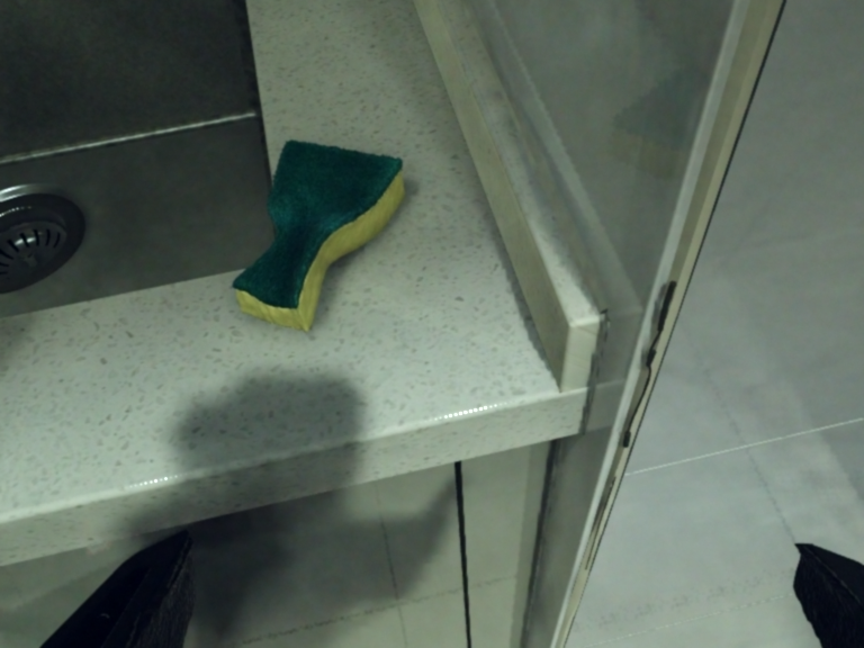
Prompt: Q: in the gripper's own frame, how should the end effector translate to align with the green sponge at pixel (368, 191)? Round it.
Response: 4 cm left and 1 cm up.

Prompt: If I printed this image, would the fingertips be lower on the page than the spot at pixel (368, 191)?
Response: Yes.

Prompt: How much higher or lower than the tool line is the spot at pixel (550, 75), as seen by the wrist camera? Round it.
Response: You need 6 cm up.

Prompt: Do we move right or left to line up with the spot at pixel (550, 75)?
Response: My answer: right.

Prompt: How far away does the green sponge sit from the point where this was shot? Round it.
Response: Roughly 34 cm from the viewpoint.

